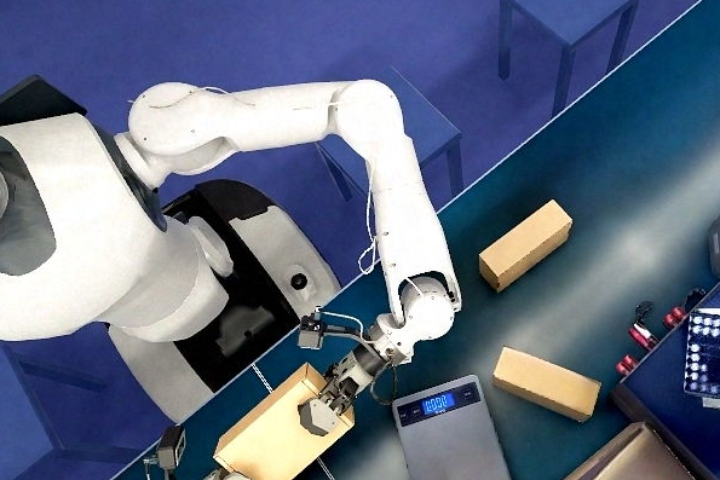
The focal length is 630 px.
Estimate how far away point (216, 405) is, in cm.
125.8
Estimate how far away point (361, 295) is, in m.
1.335
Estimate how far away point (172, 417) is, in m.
1.700
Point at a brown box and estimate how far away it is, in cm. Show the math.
Pixel: (580, 397)
Edges: (496, 364), (595, 404)
Apparent size = sqrt((595 - 496)^2 + (404 - 364)^2) = 107 px
Physical size: about 18.4 cm
Depth = focal length * physical size / apparent size = 630 * 18.4 / 107 = 108.3 cm
